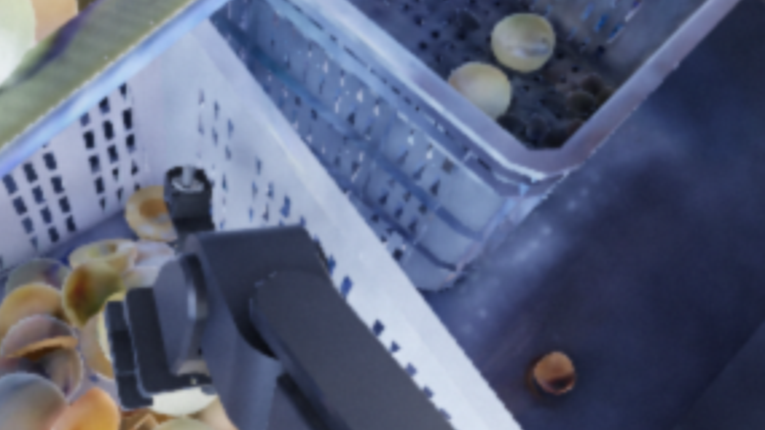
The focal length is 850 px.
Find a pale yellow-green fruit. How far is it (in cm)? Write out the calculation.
Position in the image: (527, 52)
Edge pixels: (502, 20), (544, 63)
Span in the image = √((544 − 502)² + (63 − 20)²) = 60 px
Actual span ≈ 6.2 cm
Depth = focal length × actual span / span in the image = 850 × 6.2 / 60 = 87.8 cm
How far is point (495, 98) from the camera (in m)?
0.844
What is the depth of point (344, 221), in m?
0.530
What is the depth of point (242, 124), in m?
0.571
